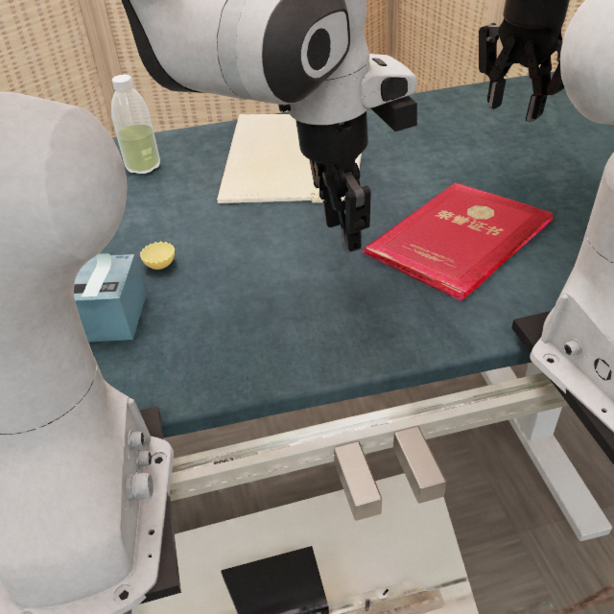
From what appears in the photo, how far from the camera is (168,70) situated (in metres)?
0.563

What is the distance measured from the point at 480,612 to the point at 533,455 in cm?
39.1

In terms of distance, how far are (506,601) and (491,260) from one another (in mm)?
771

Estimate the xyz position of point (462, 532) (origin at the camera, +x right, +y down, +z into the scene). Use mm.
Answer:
(334, 485, 1363)

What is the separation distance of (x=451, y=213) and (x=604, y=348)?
0.370 meters

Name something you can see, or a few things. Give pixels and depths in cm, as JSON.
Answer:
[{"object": "yellow scalloped small cup", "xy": [156, 261], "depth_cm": 90.0}, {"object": "red certificate folder", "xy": [477, 221], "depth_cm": 91.9}, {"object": "translucent bottle", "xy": [124, 106], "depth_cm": 101.2}, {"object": "long pale strip", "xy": [94, 282], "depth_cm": 76.3}]

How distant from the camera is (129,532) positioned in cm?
54.6

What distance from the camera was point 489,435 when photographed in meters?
1.547

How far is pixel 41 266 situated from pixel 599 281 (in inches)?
19.71

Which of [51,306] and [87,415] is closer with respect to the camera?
[51,306]

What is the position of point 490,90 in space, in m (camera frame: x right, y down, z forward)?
(0.254, -0.299, 0.879)

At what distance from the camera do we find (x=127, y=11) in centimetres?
54.1

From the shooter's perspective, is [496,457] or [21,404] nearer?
[21,404]

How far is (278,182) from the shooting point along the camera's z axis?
1.026 meters

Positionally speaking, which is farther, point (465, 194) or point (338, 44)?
point (465, 194)

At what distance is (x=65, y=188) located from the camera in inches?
14.06

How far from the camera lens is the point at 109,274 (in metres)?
0.774

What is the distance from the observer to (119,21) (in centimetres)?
163.7
